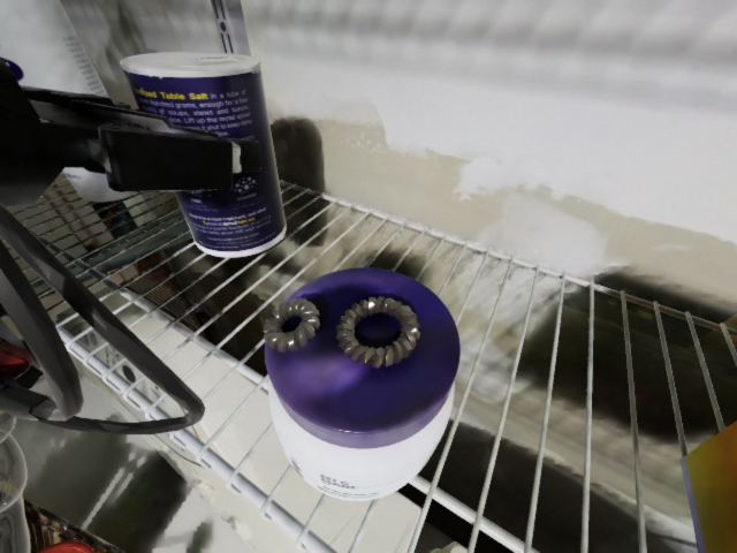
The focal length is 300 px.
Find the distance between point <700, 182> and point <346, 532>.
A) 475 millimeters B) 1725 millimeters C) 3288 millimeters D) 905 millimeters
A)
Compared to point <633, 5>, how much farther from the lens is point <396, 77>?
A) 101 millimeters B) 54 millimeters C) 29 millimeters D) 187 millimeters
A)
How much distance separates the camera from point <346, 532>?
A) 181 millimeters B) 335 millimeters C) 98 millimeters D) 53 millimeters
B)
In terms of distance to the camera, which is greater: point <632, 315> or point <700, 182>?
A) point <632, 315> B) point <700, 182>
A)
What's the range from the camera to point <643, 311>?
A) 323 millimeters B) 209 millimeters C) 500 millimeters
A)
